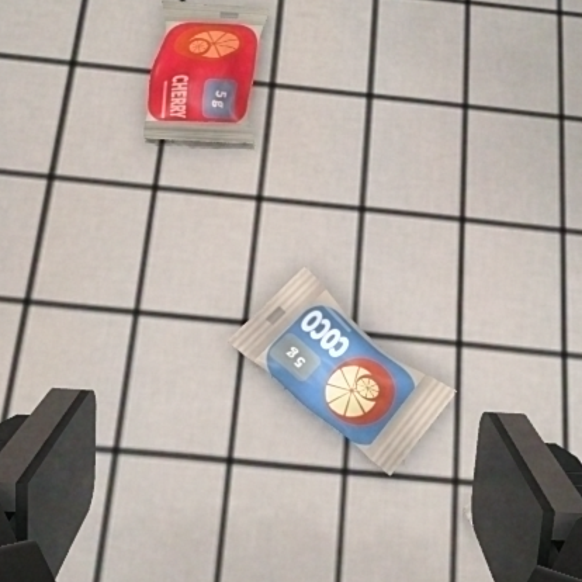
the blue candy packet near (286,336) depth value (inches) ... 11.6
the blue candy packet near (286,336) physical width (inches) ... 1.3
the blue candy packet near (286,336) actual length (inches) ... 2.7
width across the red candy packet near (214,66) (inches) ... 1.5
